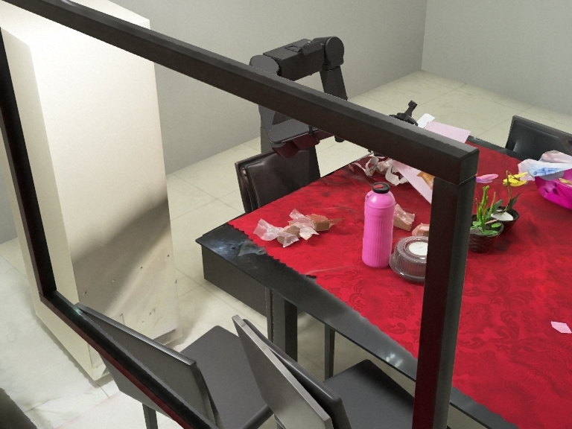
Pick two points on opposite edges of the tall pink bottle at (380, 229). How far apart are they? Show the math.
Physical size ≈ 9.5 cm
Edges: (364, 228), (392, 230)
Size in the image = sqrt((392 - 364)^2 + (230 - 228)^2) = 28 px
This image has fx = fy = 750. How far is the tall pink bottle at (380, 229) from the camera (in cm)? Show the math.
Depth = focal length * physical size / size in the image = 750 * 9.5 / 28 = 254.5 cm
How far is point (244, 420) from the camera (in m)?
2.407
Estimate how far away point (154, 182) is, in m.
2.931
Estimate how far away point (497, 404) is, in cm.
204.8
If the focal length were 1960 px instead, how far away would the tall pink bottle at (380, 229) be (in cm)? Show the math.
Depth = focal length * physical size / size in the image = 1960 * 9.5 / 28 = 665.0 cm
